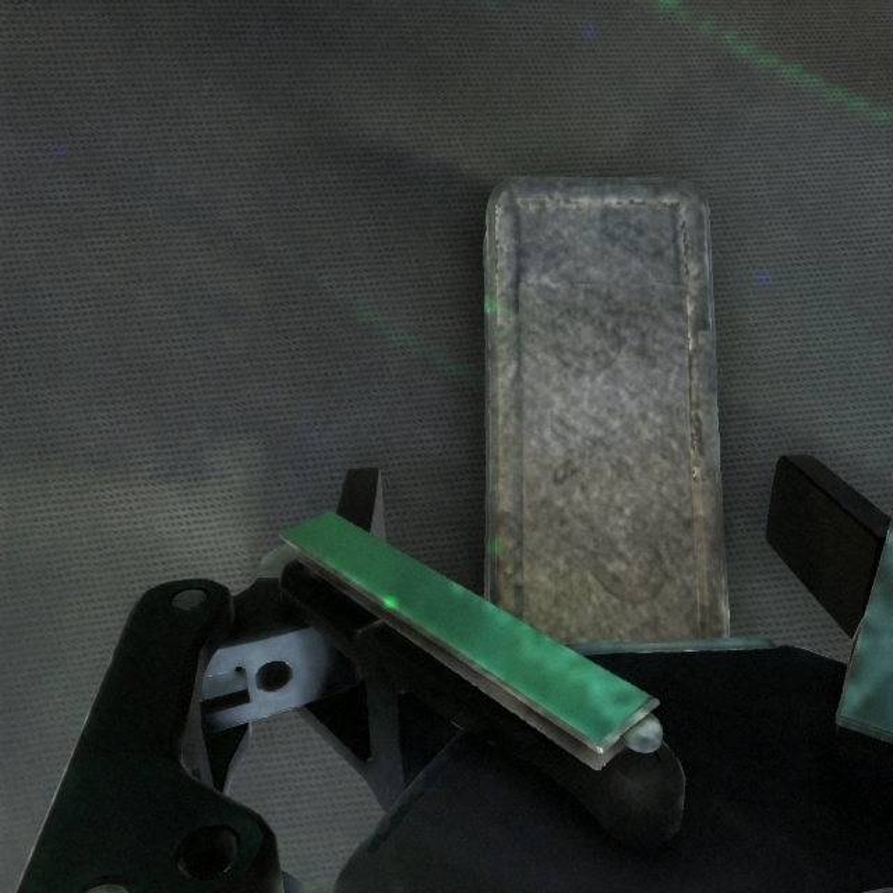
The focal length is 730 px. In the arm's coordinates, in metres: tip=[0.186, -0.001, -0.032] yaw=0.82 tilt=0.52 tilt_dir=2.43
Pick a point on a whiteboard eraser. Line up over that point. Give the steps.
Whiteboard eraser: pixel (574, 307)
Where the gripper would land: (560, 480)
Error right in the image ≈ 0.001 m
Error up in the image ≈ 0.037 m
Image right, in the arm's axes = (cos(yaw), sin(yaw)) = (cos(0.82), sin(0.82)) = (0.682, 0.731)
Image up, in the arm's axes = (-sin(yaw), cos(yaw)) = (-0.731, 0.682)
Move = error right × image right + error up × image up = 0.001 × (0.682, 0.731) + 0.037 × (-0.731, 0.682) = (-0.026, 0.026) m
Goal = tip + move = (0.186, -0.001) + (-0.026, 0.026) = (0.160, 0.025) m
Distance to move = √((-0.026)² + 0.026²) = 0.037 m
Lined up before moving (within 0.02 m)? 0.037 ≥ 0.02, so no
